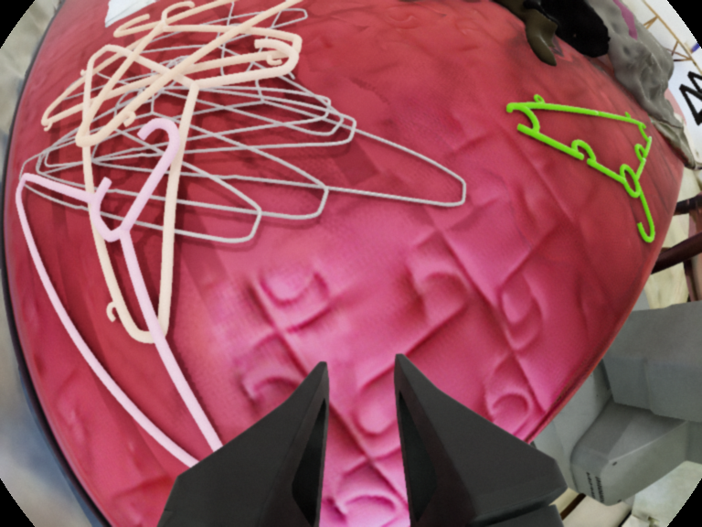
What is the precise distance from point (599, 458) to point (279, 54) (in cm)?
83.3

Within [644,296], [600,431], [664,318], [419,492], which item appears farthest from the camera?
[644,296]

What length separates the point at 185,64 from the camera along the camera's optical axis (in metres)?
0.17

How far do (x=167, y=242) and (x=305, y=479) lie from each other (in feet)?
0.57

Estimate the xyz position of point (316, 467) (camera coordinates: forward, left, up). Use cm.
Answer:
(7.8, 1.2, -6.9)

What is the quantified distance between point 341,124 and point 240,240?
0.420 feet

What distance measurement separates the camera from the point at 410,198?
0.699 ft

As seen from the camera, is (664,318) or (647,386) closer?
(647,386)

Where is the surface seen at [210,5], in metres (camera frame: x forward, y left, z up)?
(0.222, 0.179, 0.329)

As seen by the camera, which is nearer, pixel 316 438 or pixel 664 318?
pixel 316 438

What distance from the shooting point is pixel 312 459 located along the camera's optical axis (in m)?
0.08

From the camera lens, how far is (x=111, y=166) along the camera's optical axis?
0.20 meters

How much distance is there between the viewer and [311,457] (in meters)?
0.08

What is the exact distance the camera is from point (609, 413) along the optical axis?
396 millimetres

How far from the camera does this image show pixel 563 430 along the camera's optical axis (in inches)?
16.12

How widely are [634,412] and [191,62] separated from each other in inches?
36.53

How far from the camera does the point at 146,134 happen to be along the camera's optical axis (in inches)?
6.51
